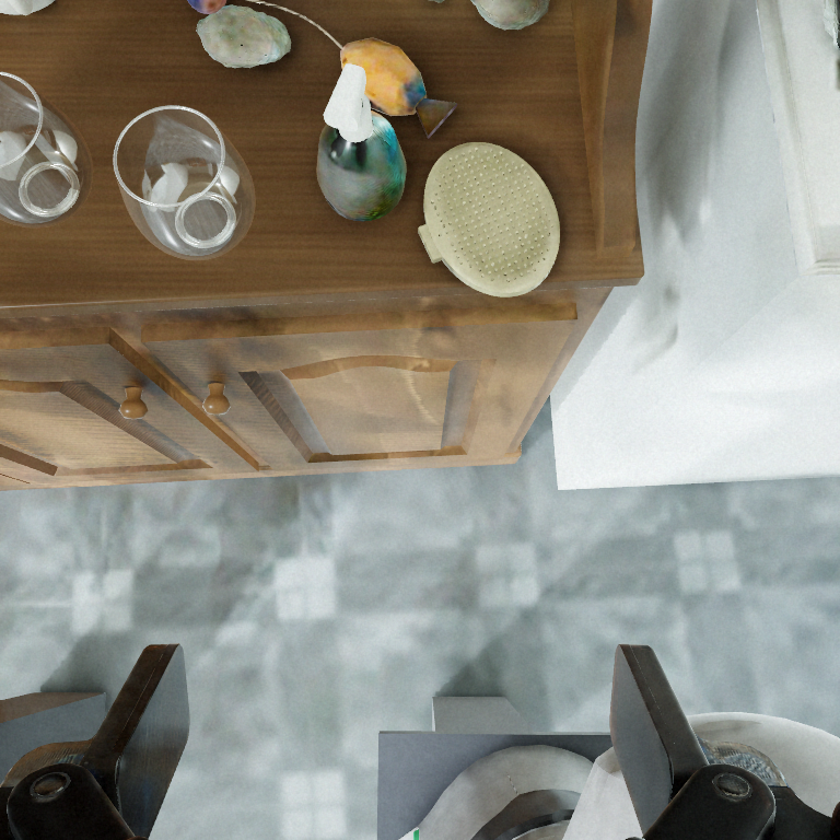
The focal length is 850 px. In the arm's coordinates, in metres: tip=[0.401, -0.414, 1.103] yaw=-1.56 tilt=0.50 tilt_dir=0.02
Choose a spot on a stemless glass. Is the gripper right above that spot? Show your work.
Stemless glass: pixel (212, 196)
Going straight down, the gripper lands at: (420, 609)
Offset right in the picture ≈ -0.124 m
Offset up in the picture ≈ 0.256 m
Picture right, in the arm's axes = (cos(yaw), sin(yaw)) = (cos(-1.56), sin(-1.56)) = (0.011, -1.000)
Picture up, in the arm's axes = (-sin(yaw), cos(yaw)) = (1.000, 0.011)
Move = offset right * picture right + offset up * picture up = -0.124 * (0.011, -1.000) + 0.256 * (1.000, 0.011) = (0.255, 0.127) m
New position = tip + move = (0.401, -0.414) + (0.255, 0.127) = (0.656, -0.287) m
Distance to move = sqrt(0.255^2 + 0.127^2) = 0.285 m
Lined up (within 0.02 m)? 0.285 >= 0.02, so no
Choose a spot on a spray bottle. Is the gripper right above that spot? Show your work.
Spray bottle: pixel (376, 184)
Going straight down, the gripper lands at: (420, 609)
Offset right in the picture ≈ -0.026 m
Offset up in the picture ≈ 0.285 m
Picture right, in the arm's axes = (cos(yaw), sin(yaw)) = (cos(-1.56), sin(-1.56)) = (0.011, -1.000)
Picture up, in the arm's axes = (-sin(yaw), cos(yaw)) = (1.000, 0.011)
Move = offset right * picture right + offset up * picture up = -0.026 * (0.011, -1.000) + 0.285 * (1.000, 0.011) = (0.285, 0.029) m
New position = tip + move = (0.401, -0.414) + (0.285, 0.029) = (0.686, -0.385) m
Distance to move = sqrt(0.285^2 + 0.029^2) = 0.286 m
Lined up (within 0.02 m)? 0.286 >= 0.02, so no
